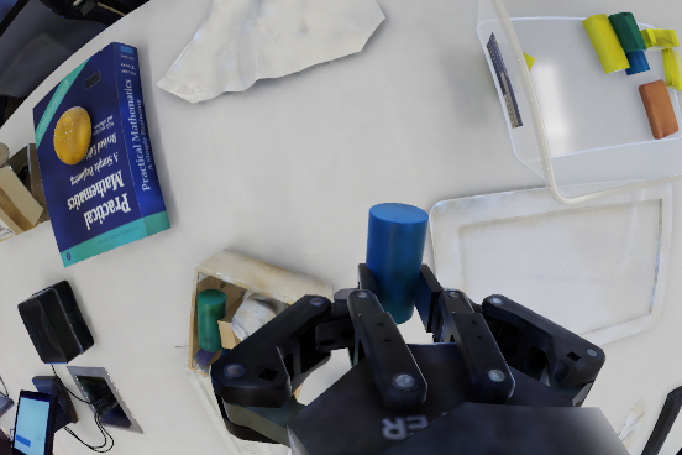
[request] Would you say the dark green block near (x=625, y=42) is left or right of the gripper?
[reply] Right
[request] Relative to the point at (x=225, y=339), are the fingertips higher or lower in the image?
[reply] Higher
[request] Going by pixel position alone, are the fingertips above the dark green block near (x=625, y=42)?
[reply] Nope
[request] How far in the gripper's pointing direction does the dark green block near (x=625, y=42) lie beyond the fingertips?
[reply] Approx. 9.3 cm
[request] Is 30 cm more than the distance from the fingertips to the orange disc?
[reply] Nope
